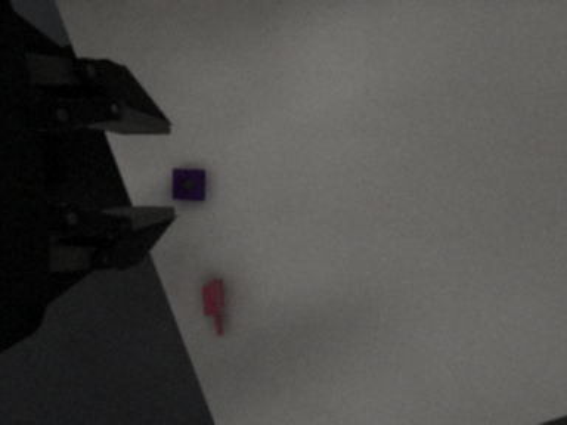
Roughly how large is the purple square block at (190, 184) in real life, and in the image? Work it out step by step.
Physical size ≈ 2.3 cm
Opposite edges: (173, 184), (205, 184)
Apparent size = 205 - 173 = 32 px
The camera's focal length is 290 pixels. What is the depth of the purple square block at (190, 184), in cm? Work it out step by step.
Distance from the camera = focal length · physical size / apparent size = 290 · 2.3 / 32 = 20.8 cm
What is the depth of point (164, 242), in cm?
21.0
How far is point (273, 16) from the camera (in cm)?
19.9
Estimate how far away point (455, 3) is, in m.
0.195
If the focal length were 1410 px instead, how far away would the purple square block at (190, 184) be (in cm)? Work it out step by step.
Distance from the camera = focal length · physical size / apparent size = 1410 · 2.3 / 32 = 101.3 cm
